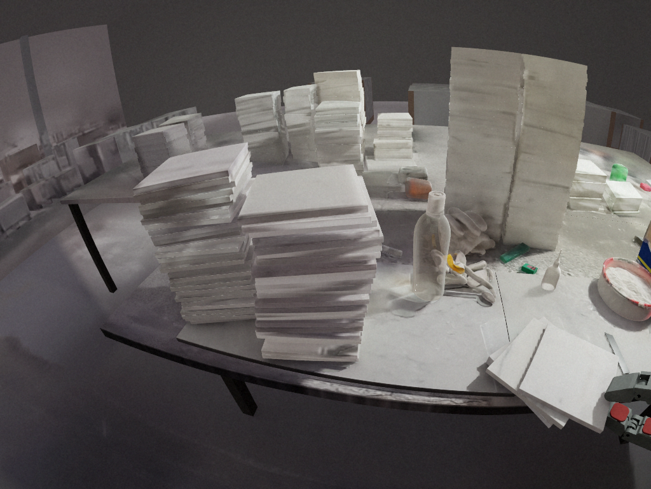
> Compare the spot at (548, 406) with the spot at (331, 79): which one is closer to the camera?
spot at (548, 406)
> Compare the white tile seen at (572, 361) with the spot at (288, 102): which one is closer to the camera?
white tile seen at (572, 361)
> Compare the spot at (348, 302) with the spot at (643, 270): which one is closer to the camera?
spot at (348, 302)
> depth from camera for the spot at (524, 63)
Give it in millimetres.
497
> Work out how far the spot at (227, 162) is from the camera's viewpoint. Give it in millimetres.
438
